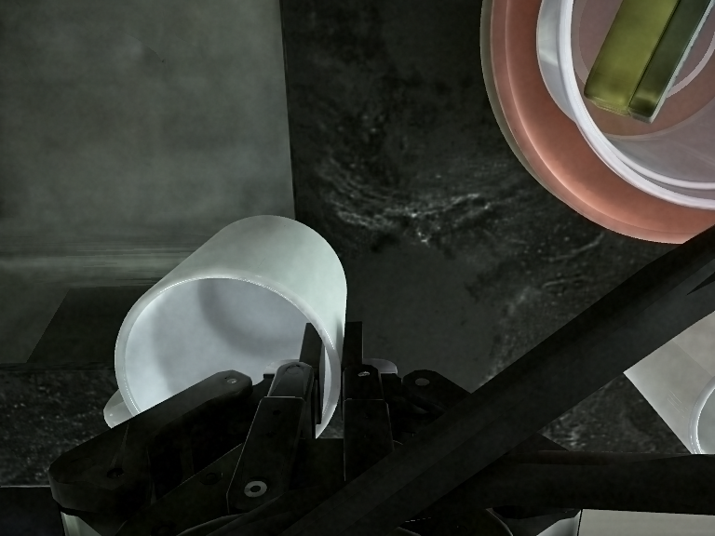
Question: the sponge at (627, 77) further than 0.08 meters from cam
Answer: yes

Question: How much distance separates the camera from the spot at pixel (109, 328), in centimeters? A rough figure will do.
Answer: 37 centimeters

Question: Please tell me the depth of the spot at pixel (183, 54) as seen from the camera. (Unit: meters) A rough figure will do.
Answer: 0.40 meters

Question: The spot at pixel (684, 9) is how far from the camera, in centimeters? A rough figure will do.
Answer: 15 centimeters

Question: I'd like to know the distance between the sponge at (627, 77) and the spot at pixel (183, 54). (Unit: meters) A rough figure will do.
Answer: 0.34 meters

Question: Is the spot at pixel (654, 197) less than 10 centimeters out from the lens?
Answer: no

